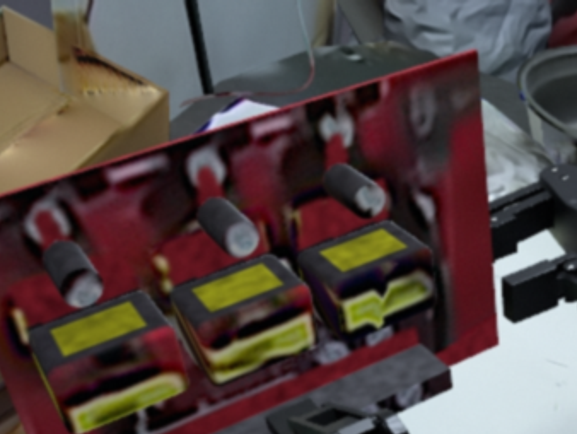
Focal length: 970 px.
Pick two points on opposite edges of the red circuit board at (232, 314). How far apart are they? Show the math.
Physical size ≈ 17.9 cm
Edge pixels: (5, 384), (491, 235)
Size in the image = √((491 − 5)² + (384 − 235)²) = 508 px
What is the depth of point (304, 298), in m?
0.304
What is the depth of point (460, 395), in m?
0.587
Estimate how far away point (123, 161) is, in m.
0.287
